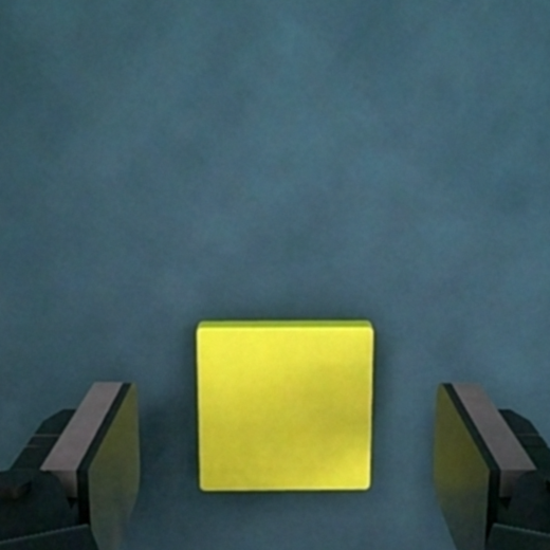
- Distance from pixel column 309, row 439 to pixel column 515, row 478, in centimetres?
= 6.5
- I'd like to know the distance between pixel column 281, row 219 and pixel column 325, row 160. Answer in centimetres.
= 1.5
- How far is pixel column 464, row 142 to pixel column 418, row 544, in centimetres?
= 8.8
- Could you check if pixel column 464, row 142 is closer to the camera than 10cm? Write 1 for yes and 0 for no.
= 0
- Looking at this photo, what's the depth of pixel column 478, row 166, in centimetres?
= 16.8
